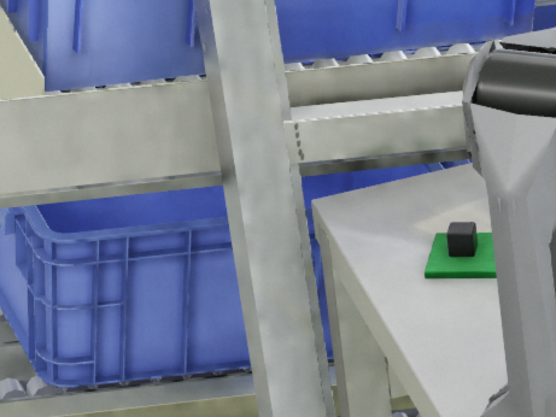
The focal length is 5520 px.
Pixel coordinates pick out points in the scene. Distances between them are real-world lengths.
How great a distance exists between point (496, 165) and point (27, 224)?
1.415 m

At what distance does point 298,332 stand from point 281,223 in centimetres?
10.5

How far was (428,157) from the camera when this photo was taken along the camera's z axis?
4718mm

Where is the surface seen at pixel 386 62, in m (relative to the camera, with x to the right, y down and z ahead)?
(0.092, -0.124, 4.668)

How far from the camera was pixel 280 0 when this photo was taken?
15.431 feet

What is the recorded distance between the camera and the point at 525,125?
12.932 ft

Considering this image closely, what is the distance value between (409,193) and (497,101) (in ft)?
2.224

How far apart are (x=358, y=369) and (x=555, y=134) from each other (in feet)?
2.508

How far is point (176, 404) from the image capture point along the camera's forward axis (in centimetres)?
528.4

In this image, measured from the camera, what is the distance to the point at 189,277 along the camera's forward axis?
17.451 feet

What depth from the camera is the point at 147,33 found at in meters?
4.677

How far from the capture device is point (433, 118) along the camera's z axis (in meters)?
4.655

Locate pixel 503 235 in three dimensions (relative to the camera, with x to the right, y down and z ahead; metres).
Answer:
(0.162, 0.019, 3.963)

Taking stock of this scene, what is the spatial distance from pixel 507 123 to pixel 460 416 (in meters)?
0.423

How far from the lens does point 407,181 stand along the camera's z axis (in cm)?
465.4

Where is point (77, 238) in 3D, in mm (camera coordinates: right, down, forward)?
(-191, 28, 5250)

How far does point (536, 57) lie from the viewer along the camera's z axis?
396.6cm
